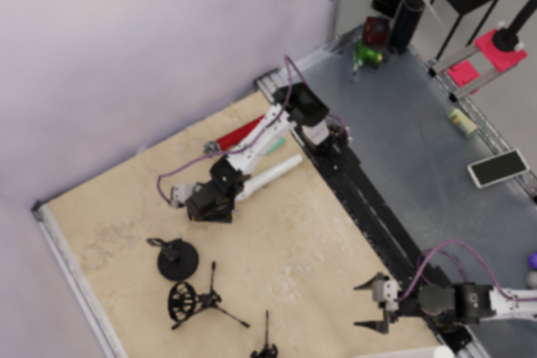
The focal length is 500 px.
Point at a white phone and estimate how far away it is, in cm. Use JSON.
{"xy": [487, 173], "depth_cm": 155.8}
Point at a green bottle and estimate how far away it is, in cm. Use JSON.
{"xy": [371, 60], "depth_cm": 162.3}
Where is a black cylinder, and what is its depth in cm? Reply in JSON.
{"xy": [405, 32], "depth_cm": 162.0}
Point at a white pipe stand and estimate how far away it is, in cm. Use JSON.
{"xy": [428, 357], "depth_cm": 63.0}
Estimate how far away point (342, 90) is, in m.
1.62
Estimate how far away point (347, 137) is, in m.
1.60
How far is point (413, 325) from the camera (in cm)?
138.0
